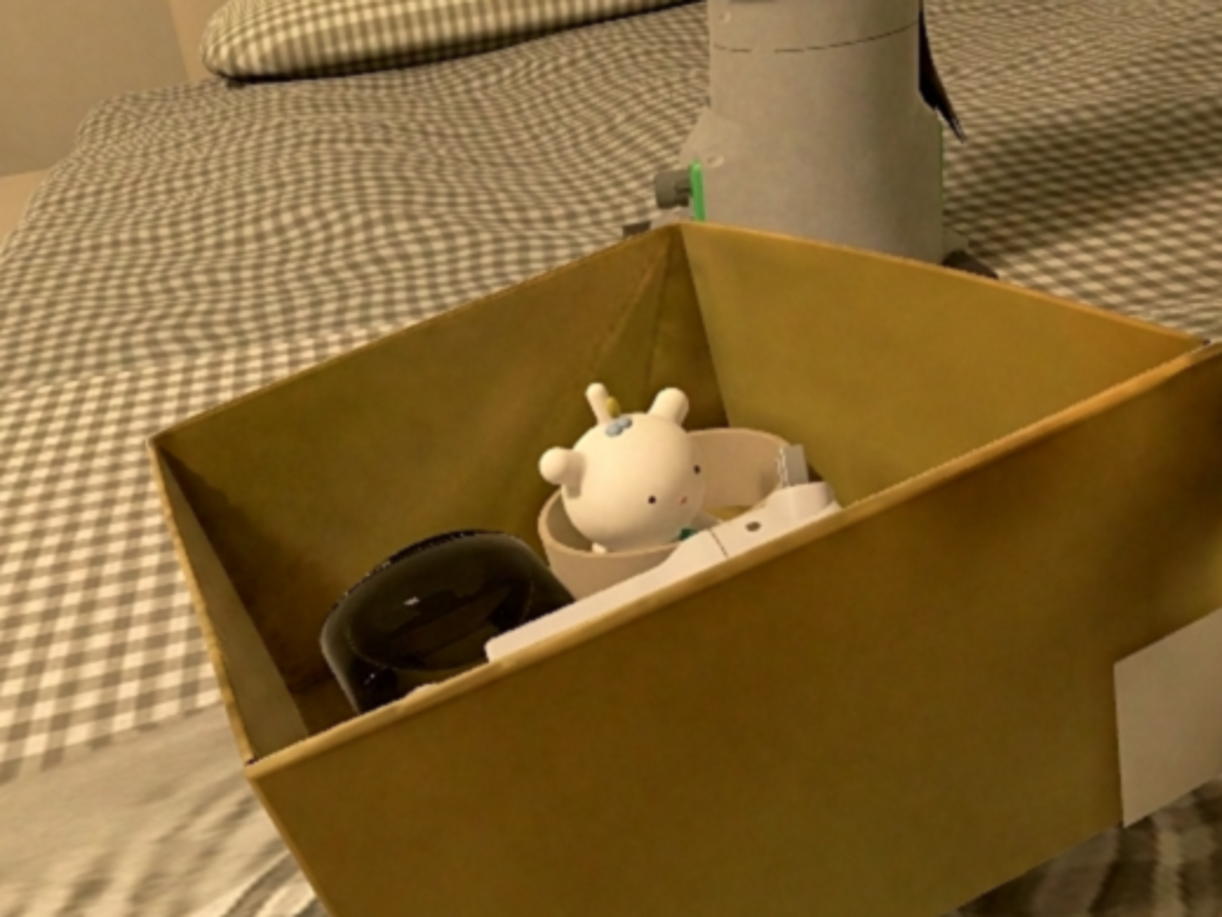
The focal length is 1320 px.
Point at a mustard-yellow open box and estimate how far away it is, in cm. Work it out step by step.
Location: (513, 875)
Endpoints: (270, 820), (1209, 338)
Span in pixels = √((1209 - 270)² + (820 - 338)²) = 1055 px
Actual span ≈ 19.2 cm
Depth = focal length × actual span / span in pixels = 1320 × 19.2 / 1055 = 24.0 cm
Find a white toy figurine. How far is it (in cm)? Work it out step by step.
Location: (649, 504)
Endpoints: (562, 484), (697, 444)
Span in pixels = √((697 - 562)² + (484 - 444)²) = 141 px
Actual span ≈ 4.4 cm
Depth = focal length × actual span / span in pixels = 1320 × 4.4 / 141 = 41.2 cm
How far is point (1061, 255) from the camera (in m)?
0.777
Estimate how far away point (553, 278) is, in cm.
42.7
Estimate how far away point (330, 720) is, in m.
0.425
